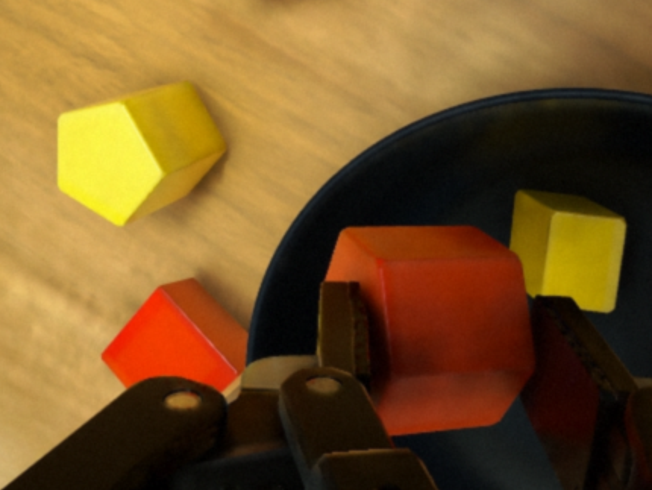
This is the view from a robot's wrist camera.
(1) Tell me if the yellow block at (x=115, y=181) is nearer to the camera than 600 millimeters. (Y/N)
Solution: Y.
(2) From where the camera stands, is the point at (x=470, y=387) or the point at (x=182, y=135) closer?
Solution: The point at (x=470, y=387).
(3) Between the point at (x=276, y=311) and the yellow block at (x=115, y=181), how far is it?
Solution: Roughly 70 millimeters.
